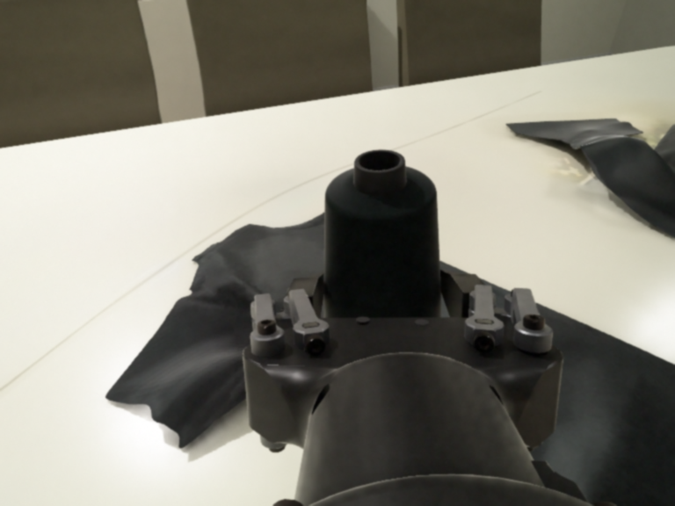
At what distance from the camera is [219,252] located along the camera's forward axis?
48.0 cm

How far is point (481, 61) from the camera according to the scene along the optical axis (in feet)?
4.149

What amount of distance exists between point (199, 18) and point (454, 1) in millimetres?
713

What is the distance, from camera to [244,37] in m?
1.067

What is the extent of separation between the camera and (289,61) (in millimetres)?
1114

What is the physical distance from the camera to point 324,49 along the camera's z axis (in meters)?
1.131

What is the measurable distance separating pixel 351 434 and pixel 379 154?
5.51 inches

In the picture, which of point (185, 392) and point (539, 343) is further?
point (185, 392)

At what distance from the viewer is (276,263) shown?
0.460 m

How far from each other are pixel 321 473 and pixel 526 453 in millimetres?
37

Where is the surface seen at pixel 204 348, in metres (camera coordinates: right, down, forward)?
(-0.116, 0.083, 0.366)

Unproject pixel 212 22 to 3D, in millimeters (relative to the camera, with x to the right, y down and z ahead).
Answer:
(-308, -568, 1034)

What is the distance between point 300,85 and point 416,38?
0.365 meters

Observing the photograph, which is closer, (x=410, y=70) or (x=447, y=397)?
(x=447, y=397)

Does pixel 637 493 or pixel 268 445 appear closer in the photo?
pixel 268 445

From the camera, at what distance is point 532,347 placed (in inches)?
4.60

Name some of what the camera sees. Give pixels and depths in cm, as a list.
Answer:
- black thread cone (388, 199): 17.7 cm
- dark fabric strip (613, 161): 53.2 cm

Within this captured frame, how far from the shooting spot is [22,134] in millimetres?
973
